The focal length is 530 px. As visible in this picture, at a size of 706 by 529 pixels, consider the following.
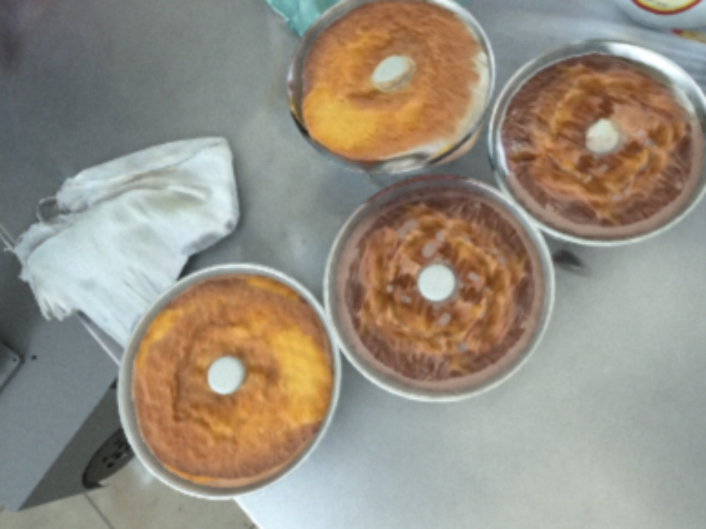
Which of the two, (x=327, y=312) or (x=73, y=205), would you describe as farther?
(x=73, y=205)

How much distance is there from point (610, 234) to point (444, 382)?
189 millimetres

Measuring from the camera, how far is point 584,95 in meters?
0.457

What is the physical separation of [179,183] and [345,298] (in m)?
0.245

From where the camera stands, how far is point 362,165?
0.484 meters

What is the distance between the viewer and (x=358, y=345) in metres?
0.455

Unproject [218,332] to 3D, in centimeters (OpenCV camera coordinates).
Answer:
(-11.5, 5.9, 47.7)

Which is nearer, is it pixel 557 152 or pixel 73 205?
pixel 557 152

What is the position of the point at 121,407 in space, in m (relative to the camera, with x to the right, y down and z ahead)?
(-0.196, 0.123, 0.483)

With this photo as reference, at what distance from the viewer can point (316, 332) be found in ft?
1.524

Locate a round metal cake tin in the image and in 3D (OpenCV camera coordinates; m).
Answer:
[292,88], at (-0.056, -0.170, 0.524)

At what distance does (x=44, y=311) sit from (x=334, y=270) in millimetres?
332

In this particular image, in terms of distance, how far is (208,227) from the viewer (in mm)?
570

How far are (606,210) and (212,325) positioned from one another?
0.354m

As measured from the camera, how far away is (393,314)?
0.448 metres

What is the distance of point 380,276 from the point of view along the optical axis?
1.510 feet

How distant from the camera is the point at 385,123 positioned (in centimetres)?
48.9

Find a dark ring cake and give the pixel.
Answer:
[458,225]

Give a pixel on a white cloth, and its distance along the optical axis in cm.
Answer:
(130,263), 56.7 cm

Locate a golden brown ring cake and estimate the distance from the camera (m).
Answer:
[336, 77], 0.509 m

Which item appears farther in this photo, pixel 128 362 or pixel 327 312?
pixel 128 362
